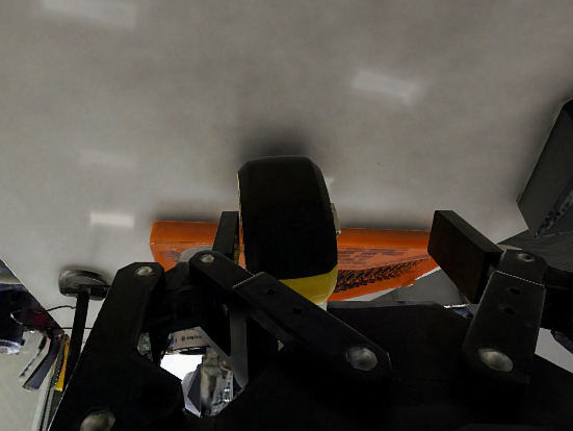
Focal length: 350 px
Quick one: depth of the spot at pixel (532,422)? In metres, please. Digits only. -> 0.071
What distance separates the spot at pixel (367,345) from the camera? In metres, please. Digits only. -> 0.076
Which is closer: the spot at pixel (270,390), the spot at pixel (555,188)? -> spot at pixel (270,390)
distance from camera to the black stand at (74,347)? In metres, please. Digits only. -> 0.340
